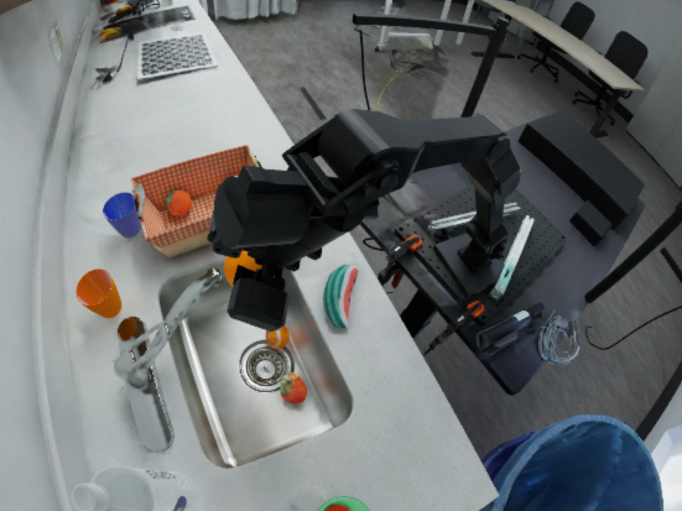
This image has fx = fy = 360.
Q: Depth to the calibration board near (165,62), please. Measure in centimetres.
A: 112.2 cm.
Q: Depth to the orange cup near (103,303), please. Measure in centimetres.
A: 53.1 cm.
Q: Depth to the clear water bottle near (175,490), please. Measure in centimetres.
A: 35.6 cm.
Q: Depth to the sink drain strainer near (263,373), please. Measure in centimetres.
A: 75.5 cm.
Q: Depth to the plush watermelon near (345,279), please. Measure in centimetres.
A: 65.5 cm.
